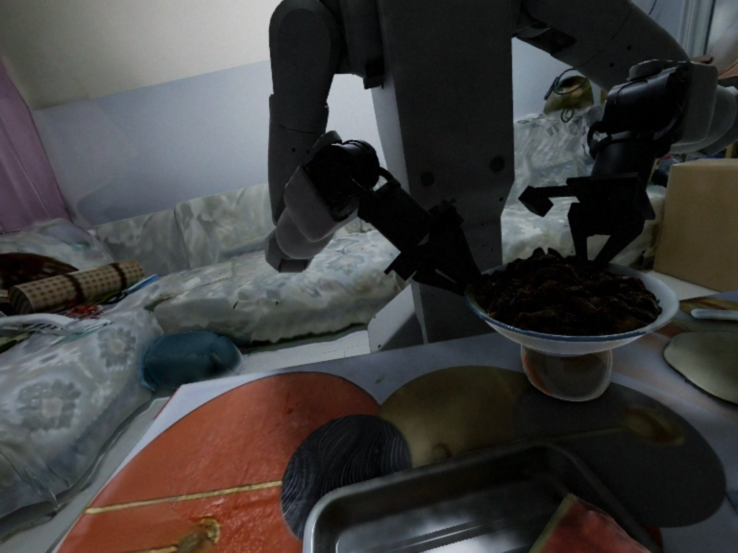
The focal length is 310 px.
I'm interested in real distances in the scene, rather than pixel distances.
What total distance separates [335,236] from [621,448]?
6.123 ft

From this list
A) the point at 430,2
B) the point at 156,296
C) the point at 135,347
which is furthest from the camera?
the point at 156,296

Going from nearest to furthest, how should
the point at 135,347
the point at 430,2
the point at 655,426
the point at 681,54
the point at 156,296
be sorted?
1. the point at 655,426
2. the point at 430,2
3. the point at 681,54
4. the point at 135,347
5. the point at 156,296

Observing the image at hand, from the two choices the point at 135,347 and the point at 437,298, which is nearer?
the point at 437,298

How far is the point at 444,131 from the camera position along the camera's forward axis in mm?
493

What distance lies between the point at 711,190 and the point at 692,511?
5.743 ft

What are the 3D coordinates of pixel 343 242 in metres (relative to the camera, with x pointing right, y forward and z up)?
(-0.167, 1.999, 0.223)

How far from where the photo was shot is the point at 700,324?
0.500m

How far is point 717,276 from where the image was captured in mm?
1417

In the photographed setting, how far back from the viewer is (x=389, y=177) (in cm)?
39.3

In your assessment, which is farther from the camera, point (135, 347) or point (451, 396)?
point (135, 347)

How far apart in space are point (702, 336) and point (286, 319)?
5.005 feet

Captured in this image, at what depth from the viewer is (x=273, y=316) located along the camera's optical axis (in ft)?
5.374

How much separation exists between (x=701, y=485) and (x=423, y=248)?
1.171 ft

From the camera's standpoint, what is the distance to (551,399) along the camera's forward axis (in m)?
0.423

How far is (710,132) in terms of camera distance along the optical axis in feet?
1.511

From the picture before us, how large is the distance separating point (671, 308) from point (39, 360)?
1.821 m

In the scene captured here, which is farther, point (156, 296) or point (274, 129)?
point (156, 296)

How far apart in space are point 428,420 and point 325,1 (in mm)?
671

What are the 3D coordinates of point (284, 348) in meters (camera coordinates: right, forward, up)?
(-0.474, 1.722, -0.403)

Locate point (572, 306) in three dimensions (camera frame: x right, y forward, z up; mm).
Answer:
(181, 272, -27)

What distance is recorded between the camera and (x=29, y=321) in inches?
55.34

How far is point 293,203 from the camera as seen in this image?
17.68 inches
